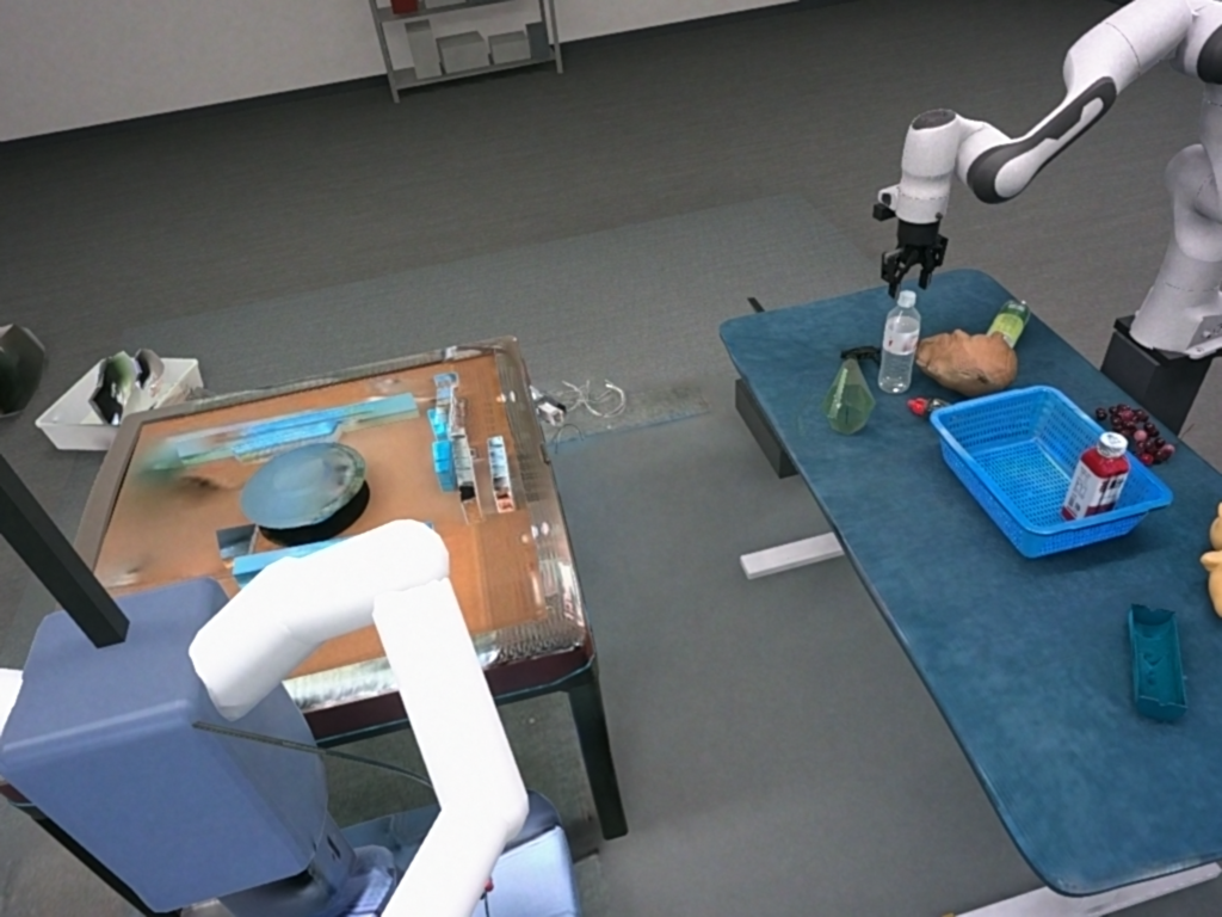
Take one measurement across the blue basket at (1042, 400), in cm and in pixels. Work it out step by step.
Actual size ≈ 26.1 cm
Edge pixels: (987, 511), (1094, 422)
Apparent size = √((1094 - 987)² + (511 - 422)²) = 139 px
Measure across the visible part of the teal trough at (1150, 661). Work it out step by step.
Actual size ≈ 7.1 cm
Edge pixels: (1132, 664), (1180, 658)
Apparent size = √((1180 - 1132)² + (664 - 658)²) = 48 px
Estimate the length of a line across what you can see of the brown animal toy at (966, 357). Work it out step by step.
Actual size ≈ 12.6 cm
Edge pixels: (966, 333), (966, 395)
Apparent size = 395 - 333 = 62 px
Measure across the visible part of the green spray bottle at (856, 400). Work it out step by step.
Actual size ≈ 9.4 cm
Edge pixels: (830, 387), (872, 409)
Apparent size = √((872 - 830)² + (409 - 387)²) = 47 px
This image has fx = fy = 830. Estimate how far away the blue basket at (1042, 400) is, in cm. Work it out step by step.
Distance from the camera = focal length × actual size / apparent size = 830 × 26.1 / 139 = 155.8 cm
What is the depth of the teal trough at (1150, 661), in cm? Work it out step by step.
Distance from the camera = focal length × actual size / apparent size = 830 × 7.1 / 48 = 122.8 cm
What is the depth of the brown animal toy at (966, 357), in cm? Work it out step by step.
Distance from the camera = focal length × actual size / apparent size = 830 × 12.6 / 62 = 168.7 cm
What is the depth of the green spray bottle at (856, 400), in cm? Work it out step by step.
Distance from the camera = focal length × actual size / apparent size = 830 × 9.4 / 47 = 166.0 cm
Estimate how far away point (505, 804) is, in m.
0.776
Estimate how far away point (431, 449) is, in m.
1.796
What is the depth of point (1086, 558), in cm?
140.4
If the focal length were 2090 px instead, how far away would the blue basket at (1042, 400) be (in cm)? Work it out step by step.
Distance from the camera = focal length × actual size / apparent size = 2090 × 26.1 / 139 = 392.4 cm
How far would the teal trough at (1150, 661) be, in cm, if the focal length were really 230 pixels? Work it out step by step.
Distance from the camera = focal length × actual size / apparent size = 230 × 7.1 / 48 = 34.0 cm
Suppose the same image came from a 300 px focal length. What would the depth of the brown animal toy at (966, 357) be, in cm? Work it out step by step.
Distance from the camera = focal length × actual size / apparent size = 300 × 12.6 / 62 = 61.0 cm
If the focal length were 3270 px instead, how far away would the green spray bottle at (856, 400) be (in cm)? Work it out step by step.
Distance from the camera = focal length × actual size / apparent size = 3270 × 9.4 / 47 = 654.0 cm
